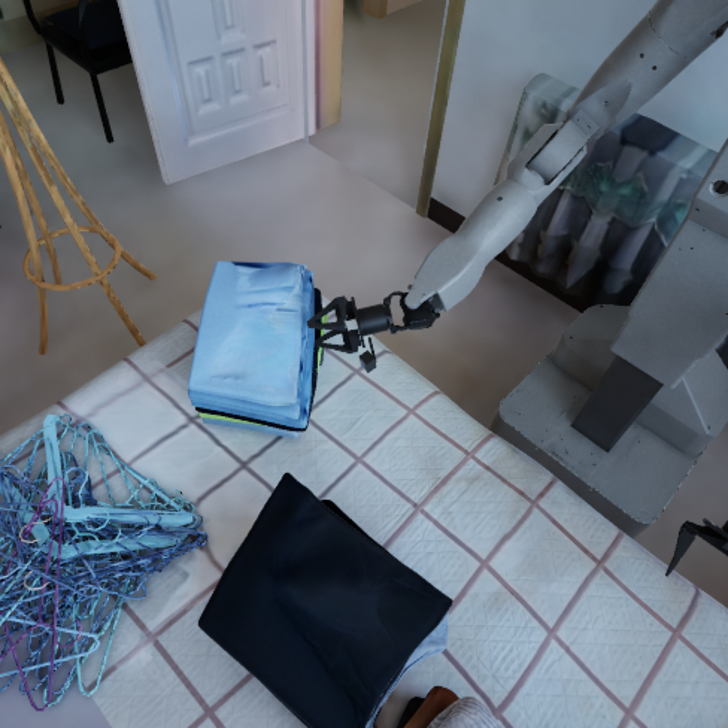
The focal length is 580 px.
Euclidean the blue shirt @ (275, 430)–the black sweater @ (319, 584) (centimeters): 44.3
distance camera to the surface at (352, 317) (centimeters): 117.1
the surface at (521, 376) z-depth (centimeters): 205.9
